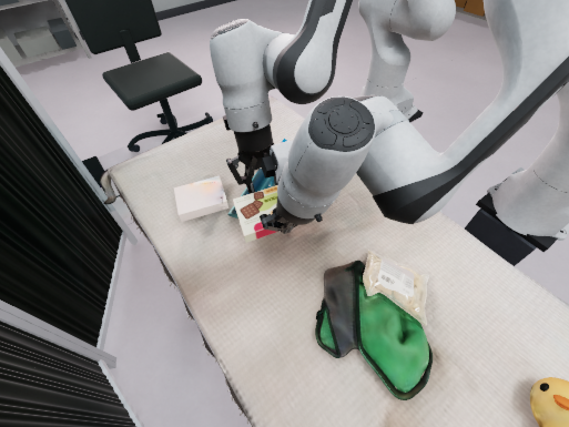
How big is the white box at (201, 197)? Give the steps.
Actual span ≈ 12.0 cm
Opposite edges: (176, 205), (223, 191)
Span in the image = √((223 − 176)² + (205 − 191)²) = 49 px
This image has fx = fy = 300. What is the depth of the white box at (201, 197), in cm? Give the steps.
Distance = focal length × actual span / span in the image = 300 × 12.0 / 49 = 73.5 cm
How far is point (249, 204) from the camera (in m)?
0.64
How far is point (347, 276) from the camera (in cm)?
63.5
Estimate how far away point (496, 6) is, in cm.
28.5
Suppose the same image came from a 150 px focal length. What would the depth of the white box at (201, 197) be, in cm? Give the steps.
Distance = focal length × actual span / span in the image = 150 × 12.0 / 49 = 36.7 cm
